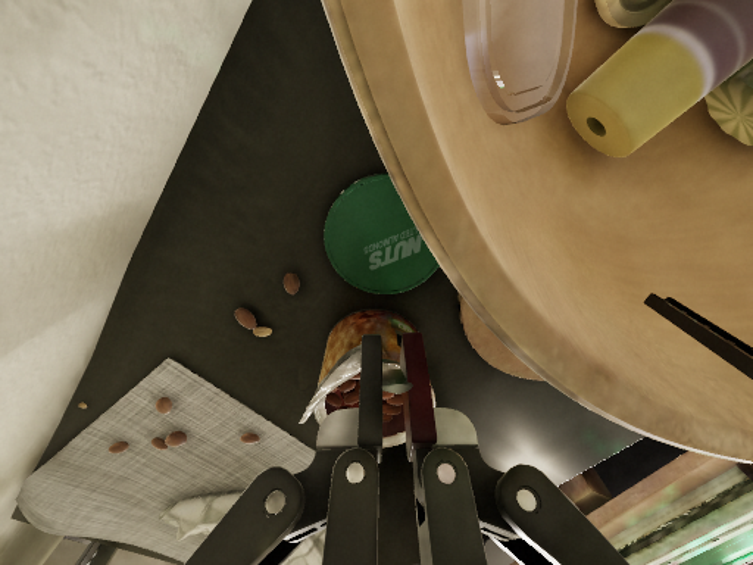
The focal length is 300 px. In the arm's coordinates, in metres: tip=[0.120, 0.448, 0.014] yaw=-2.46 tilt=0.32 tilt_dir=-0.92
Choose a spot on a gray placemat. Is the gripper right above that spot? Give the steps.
Gray placemat: pixel (112, 490)
Where the gripper would land: (383, 248)
Error right in the image ~ -0.316 m
Error up in the image ~ -0.300 m
Image right, in the arm's axes = (cos(yaw), sin(yaw)) = (cos(-2.46), sin(-2.46)) = (-0.777, -0.630)
Image up, in the arm's axes = (-sin(yaw), cos(yaw)) = (0.630, -0.777)
Move = error right * image right + error up * image up = -0.316 * (-0.777, -0.630) + (-0.300) * (0.630, -0.777) = (0.057, 0.432) m
New position = tip + move = (0.120, 0.448) + (0.057, 0.432) = (0.177, 0.880) m
Distance to move = sqrt(0.057**2 + 0.432**2) = 0.436 m
Lined up (within 0.02 m)? 0.436 >= 0.02, so no
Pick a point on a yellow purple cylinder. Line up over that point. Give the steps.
Yellow purple cylinder: pixel (640, 89)
Where the gripper would land: (383, 248)
Error right in the image ~ 0.102 m
Error up in the image ~ 0.090 m
Image right, in the arm's axes = (cos(yaw), sin(yaw)) = (cos(-2.46), sin(-2.46)) = (-0.777, -0.630)
Image up, in the arm's axes = (-sin(yaw), cos(yaw)) = (0.630, -0.777)
Move = error right * image right + error up * image up = 0.102 * (-0.777, -0.630) + 0.090 * (0.630, -0.777) = (-0.023, -0.134) m
New position = tip + move = (0.120, 0.448) + (-0.023, -0.134) = (0.097, 0.314) m
Distance to move = sqrt((-0.023)**2 + (-0.134)**2) = 0.136 m
Lined up to begin with (within 0.02 m)? 0.136 >= 0.02, so no
